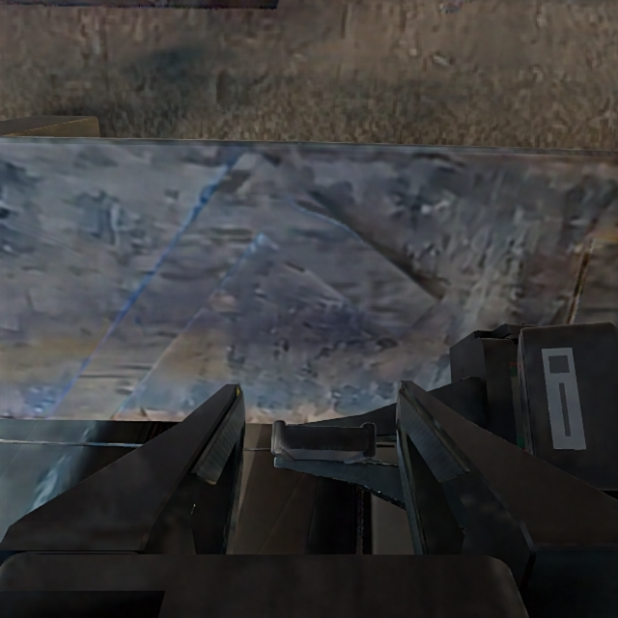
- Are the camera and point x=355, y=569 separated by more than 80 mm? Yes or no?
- no
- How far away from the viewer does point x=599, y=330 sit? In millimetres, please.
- approx. 126 mm
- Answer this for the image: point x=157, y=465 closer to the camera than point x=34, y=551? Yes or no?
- no
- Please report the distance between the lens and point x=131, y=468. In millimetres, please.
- approx. 88 mm
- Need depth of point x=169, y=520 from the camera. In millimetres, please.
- approx. 79 mm
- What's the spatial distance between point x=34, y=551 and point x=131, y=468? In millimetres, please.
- approx. 23 mm
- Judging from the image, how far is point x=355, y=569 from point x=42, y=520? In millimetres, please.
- approx. 46 mm
